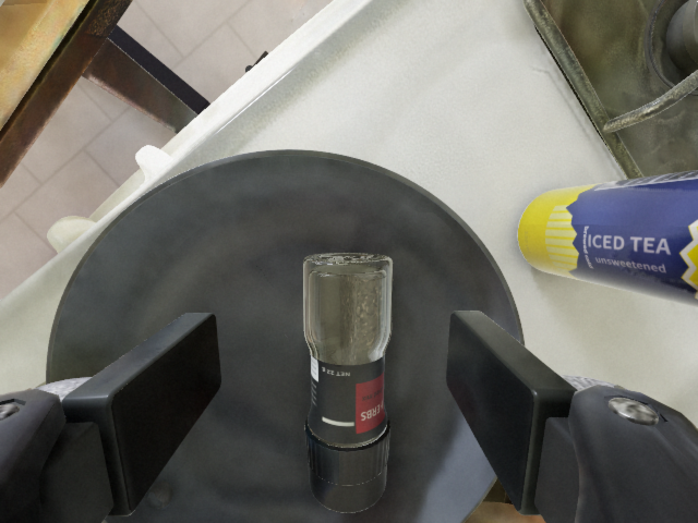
camera depth of the small glass spice jar near (347, 390): 144 millimeters.
larger camera distance the spot at (73, 312) or the grate near (602, 126): The grate near (602, 126).
Euclidean distance the grate near (602, 126) to the spot at (73, 312): 314 millimeters.
estimated depth of the spot at (614, 81): 230 millimeters.
camera-to-spot at (202, 276) distance: 170 millimeters.
